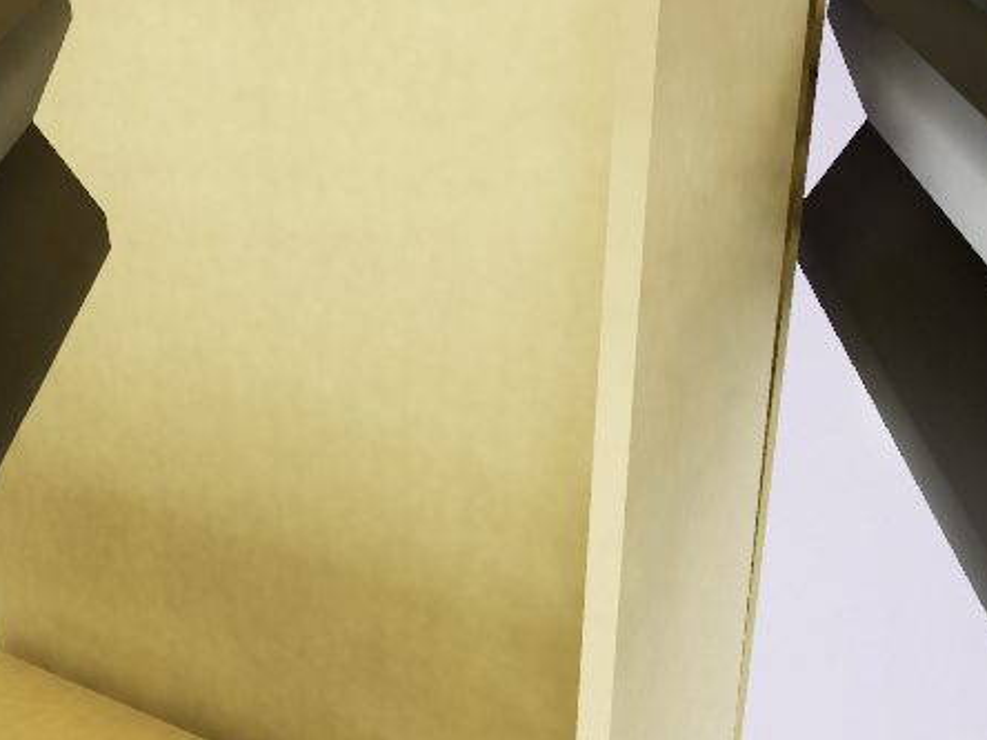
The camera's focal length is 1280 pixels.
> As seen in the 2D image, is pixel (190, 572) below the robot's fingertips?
yes
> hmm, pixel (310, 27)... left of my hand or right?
left
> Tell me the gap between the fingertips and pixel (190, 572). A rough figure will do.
about 0.06 meters
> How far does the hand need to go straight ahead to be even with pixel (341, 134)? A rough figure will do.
about 0.01 meters
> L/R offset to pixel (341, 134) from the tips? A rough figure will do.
left: 0.01 meters
